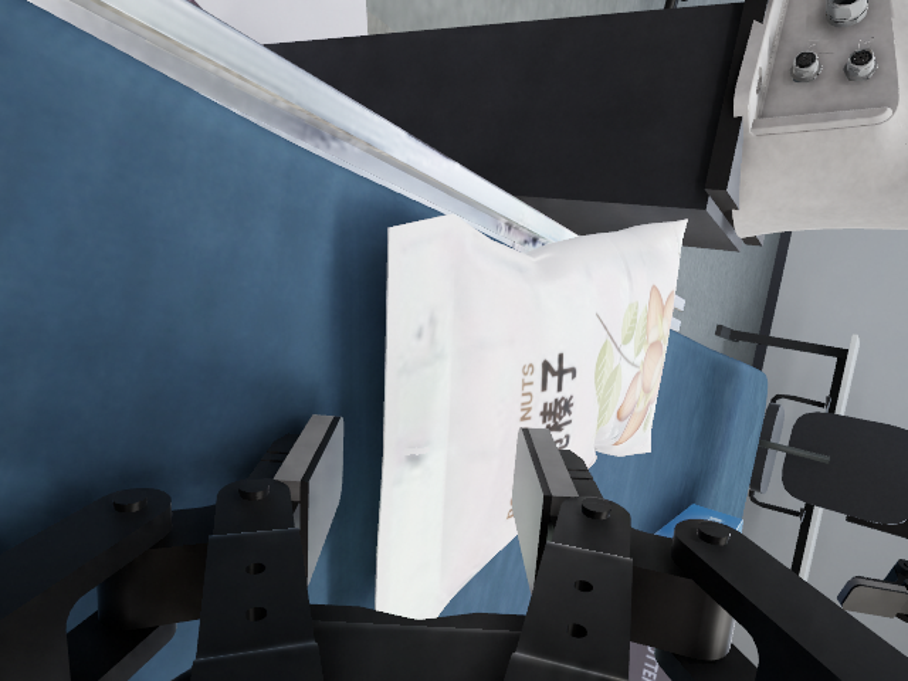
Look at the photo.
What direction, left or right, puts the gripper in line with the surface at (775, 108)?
right

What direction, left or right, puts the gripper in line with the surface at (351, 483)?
left

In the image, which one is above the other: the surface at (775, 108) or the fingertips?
the surface at (775, 108)

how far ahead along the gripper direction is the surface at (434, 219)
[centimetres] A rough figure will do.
2 centimetres

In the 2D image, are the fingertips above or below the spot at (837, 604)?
above

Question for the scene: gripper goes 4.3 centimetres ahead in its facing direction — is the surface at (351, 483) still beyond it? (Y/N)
N

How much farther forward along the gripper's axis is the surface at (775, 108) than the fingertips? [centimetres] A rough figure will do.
30 centimetres

